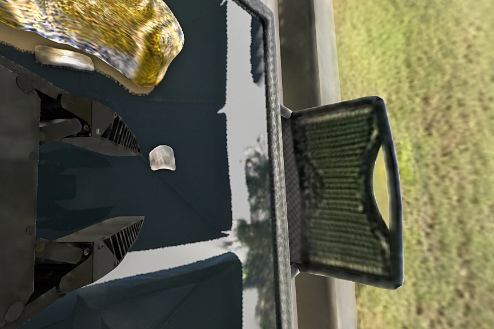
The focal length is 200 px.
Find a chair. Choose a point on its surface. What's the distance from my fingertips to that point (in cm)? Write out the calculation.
Where the fingertips would meet: at (131, 185), depth ≈ 17.7 cm
Chair: at (337, 198), depth ≈ 54.2 cm
Ahead = object depth − fingertip depth = 54.2 − 17.7 = 36.5 cm
Right of the fingertips ≈ 40.4 cm
Down from the fingertips ≈ 7.2 cm
Distance = √(ahead² + right² + down²) = √(36.5² + 40.4² + 7.2²) = 54.9 cm
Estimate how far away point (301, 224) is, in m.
0.57
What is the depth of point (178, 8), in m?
0.29
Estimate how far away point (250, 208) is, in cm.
34.9
